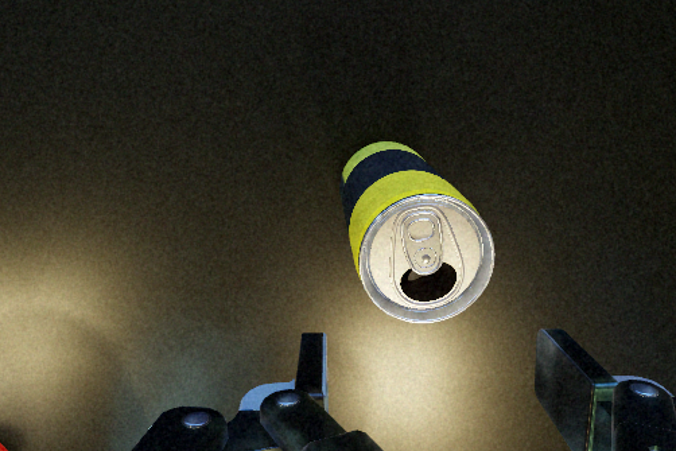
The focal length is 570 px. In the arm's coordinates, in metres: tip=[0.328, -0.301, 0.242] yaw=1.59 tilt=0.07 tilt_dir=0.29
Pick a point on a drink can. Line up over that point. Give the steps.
Drink can: at (412, 241)
Going straight down, the gripper lands at: (374, 203)
Gap right in the picture ≈ 0.003 m
Gap up in the picture ≈ 0.016 m, ignoring height (the point only appears below the landing spot because of the viewpoint)
Picture right, in the arm's axes = (cos(yaw), sin(yaw)) = (cos(1.59), sin(1.59)) = (-0.019, 1.000)
Picture up, in the arm's axes = (-sin(yaw), cos(yaw)) = (-1.000, -0.019)
Move = gap right × picture right + gap up × picture up = 0.003 × (-0.019, 1.000) + 0.016 × (-1.000, -0.019) = (-0.016, 0.003) m
Target = tip + move = (0.328, -0.301) + (-0.016, 0.003) = (0.312, -0.298) m
Distance to move = √((-0.016)² + 0.003²) = 0.016 m
Lined up already (within 0.02 m)? 0.016 < 0.02, so yes
